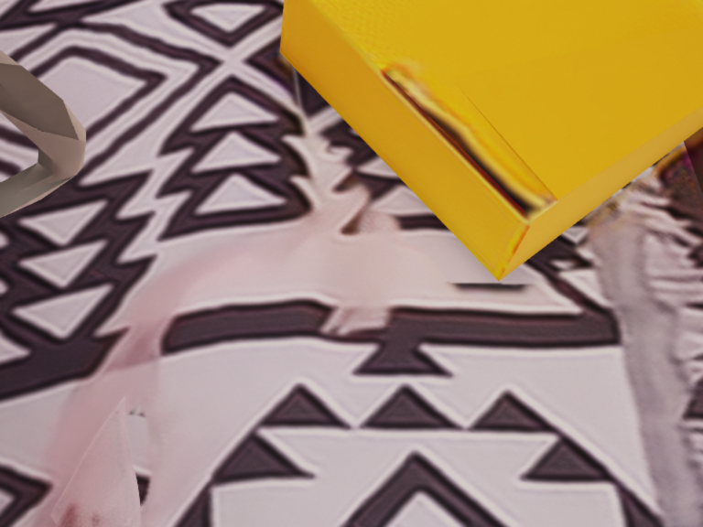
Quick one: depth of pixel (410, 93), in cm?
43.8
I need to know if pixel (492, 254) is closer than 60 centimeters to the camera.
yes
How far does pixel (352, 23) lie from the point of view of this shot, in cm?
45.3
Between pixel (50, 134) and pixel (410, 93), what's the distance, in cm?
38.6
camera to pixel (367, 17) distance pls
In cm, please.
45.6
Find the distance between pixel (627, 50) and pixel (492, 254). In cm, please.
11.8
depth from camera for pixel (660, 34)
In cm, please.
47.5
